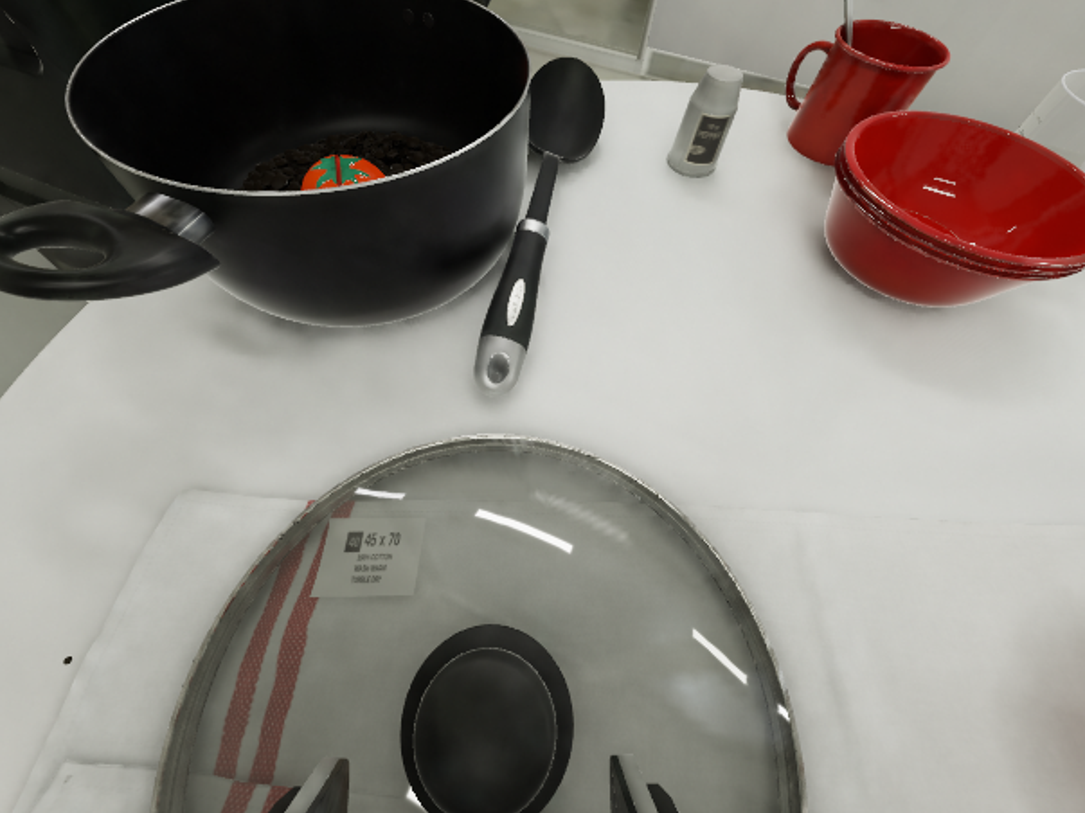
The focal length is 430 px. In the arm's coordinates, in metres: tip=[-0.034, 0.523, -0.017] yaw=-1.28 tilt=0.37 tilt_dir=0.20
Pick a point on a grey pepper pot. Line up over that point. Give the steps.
Grey pepper pot: at (702, 144)
Going straight down, the gripper lands at: (488, 748)
Offset right in the picture ~ 0.160 m
Offset up in the picture ~ 0.397 m
Picture right, in the arm's axes = (cos(yaw), sin(yaw)) = (cos(-1.28), sin(-1.28)) = (0.287, -0.958)
Picture up, in the arm's axes = (-sin(yaw), cos(yaw)) = (0.958, 0.287)
Move = offset right * picture right + offset up * picture up = 0.160 * (0.287, -0.958) + 0.397 * (0.958, 0.287) = (0.426, -0.039) m
Target = tip + move = (-0.034, 0.523) + (0.426, -0.039) = (0.392, 0.484) m
Length of the move = sqrt(0.426**2 + (-0.039)**2) = 0.428 m
Lined up already (within 0.02 m)? 0.428 >= 0.02, so no
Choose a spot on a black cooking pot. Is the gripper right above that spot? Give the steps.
Black cooking pot: at (387, 47)
Going straight down, the gripper lands at: (488, 748)
Offset right in the picture ~ -0.096 m
Offset up in the picture ~ 0.439 m
Picture right, in the arm's axes = (cos(yaw), sin(yaw)) = (cos(-1.28), sin(-1.28)) = (0.287, -0.958)
Picture up, in the arm's axes = (-sin(yaw), cos(yaw)) = (0.958, 0.287)
Move = offset right * picture right + offset up * picture up = -0.096 * (0.287, -0.958) + 0.439 * (0.958, 0.287) = (0.393, 0.218) m
Target = tip + move = (-0.034, 0.523) + (0.393, 0.218) = (0.359, 0.741) m
Length of the move = sqrt(0.393**2 + 0.218**2) = 0.449 m
Lined up (within 0.02 m)? 0.449 >= 0.02, so no
